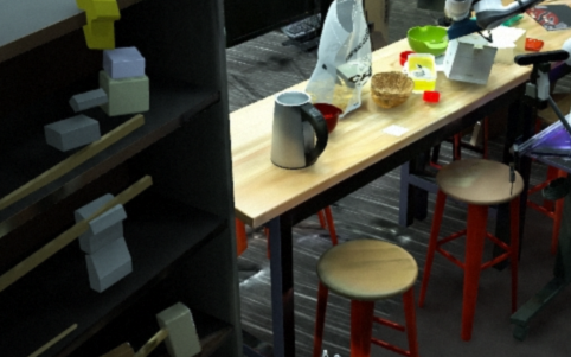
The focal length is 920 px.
Is the silver jug near [294, 123] less than 600 cm away from where the picture was taken?
Yes.

What's the extra depth of the spot at pixel [560, 4] beyond the translucent plastic bag near [348, 43]? Round it.
About 119 cm.

Would you say the wooden stool near [363, 269] is behind the white box near [474, 64], depth-wise, from the camera's view?
No.

Can you estimate how far the wicker basket near [386, 85] is from the silver jug near [294, 123]? Round it.
About 67 cm.

